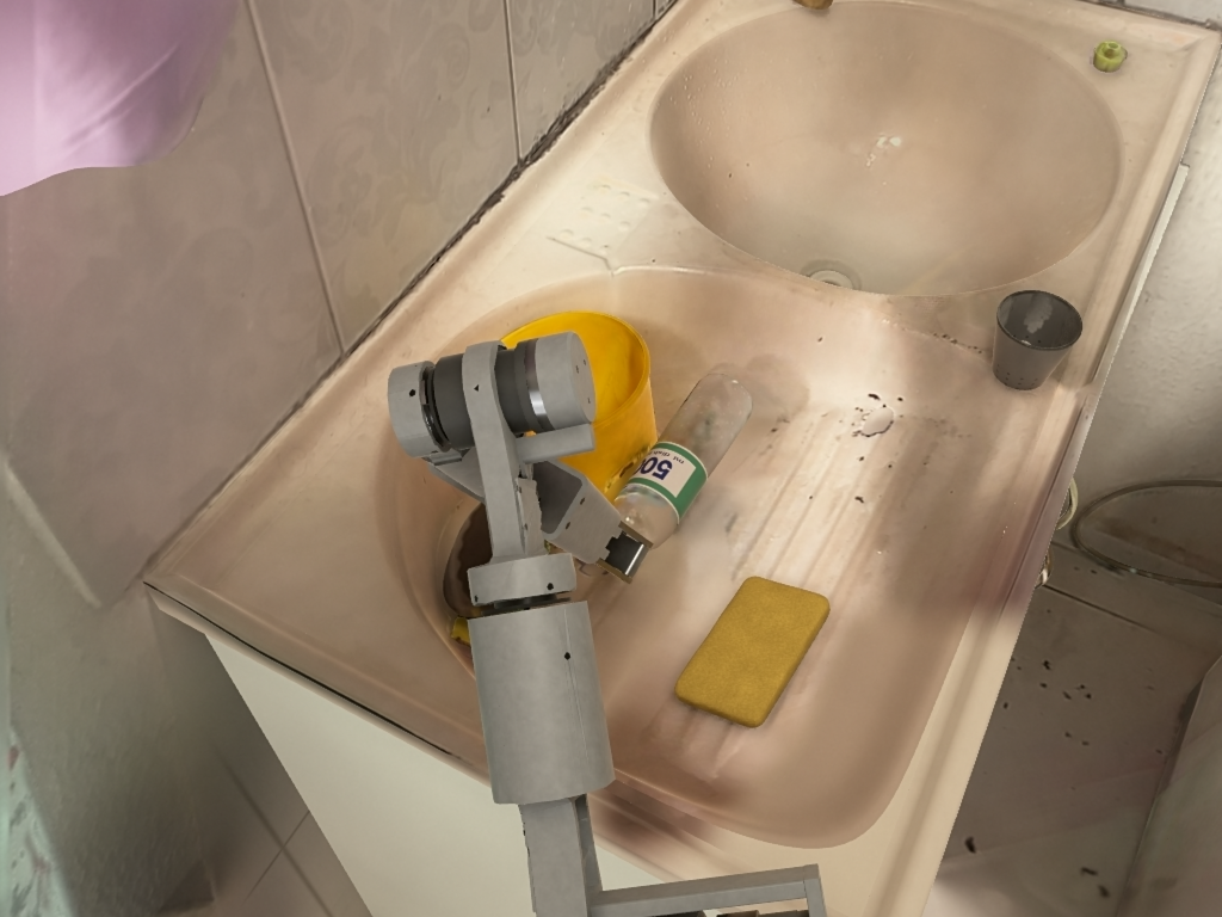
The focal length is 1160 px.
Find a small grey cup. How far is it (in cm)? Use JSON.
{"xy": [1040, 311], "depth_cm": 91.9}
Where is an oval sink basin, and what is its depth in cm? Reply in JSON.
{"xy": [809, 127], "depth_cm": 133.9}
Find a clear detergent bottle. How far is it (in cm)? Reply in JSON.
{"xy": [652, 517], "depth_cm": 90.8}
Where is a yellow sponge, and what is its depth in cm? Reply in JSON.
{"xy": [770, 651], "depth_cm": 82.8}
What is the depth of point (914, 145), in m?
1.334
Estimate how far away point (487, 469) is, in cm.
54.3
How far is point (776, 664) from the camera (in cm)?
81.9
